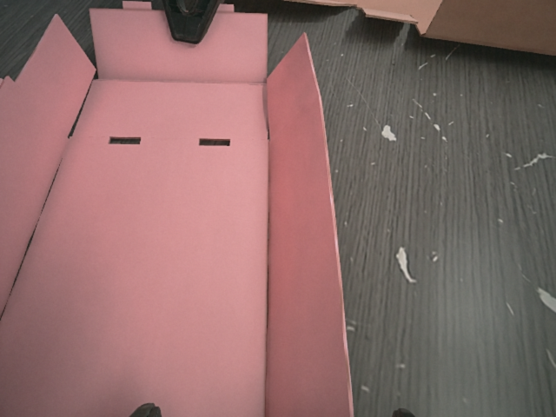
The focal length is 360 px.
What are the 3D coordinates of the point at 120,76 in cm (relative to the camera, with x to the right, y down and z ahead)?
(-8.9, -7.5, 20.4)

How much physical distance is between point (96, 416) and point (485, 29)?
10.24 inches

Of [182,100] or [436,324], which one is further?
[182,100]

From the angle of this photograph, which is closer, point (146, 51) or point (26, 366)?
point (26, 366)

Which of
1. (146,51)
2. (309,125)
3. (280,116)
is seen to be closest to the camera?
(309,125)

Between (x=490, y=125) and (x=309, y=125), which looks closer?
(x=309, y=125)

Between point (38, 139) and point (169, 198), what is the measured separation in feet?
0.207

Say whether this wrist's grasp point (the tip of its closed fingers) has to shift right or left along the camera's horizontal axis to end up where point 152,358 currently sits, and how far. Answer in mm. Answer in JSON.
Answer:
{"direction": "left", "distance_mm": 44}

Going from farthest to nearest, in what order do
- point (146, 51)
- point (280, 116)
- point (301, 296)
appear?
point (146, 51) → point (280, 116) → point (301, 296)

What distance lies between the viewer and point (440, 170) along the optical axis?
7.23 inches

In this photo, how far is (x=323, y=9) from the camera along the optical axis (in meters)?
0.255

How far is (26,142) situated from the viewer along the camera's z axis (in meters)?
0.154

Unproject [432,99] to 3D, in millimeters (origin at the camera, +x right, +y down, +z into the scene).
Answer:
(90, -64, 211)

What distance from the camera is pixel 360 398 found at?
0.423 feet

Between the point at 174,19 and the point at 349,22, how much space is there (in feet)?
0.398

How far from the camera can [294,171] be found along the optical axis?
0.154 metres

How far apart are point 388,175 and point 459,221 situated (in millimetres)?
39

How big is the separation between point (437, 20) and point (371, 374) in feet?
0.626

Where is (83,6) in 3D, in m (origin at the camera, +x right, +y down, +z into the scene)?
(-0.132, -0.137, 0.245)

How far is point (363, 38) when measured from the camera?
0.239 m

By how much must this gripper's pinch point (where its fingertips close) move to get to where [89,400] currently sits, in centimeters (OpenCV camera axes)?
(-6.3, 0.9, 3.0)

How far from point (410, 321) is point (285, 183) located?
7.6 centimetres

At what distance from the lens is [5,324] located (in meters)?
0.135

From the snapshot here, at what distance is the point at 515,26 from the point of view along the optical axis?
19.9 cm

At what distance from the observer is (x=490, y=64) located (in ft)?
0.752

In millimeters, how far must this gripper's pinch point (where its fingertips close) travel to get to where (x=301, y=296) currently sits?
43
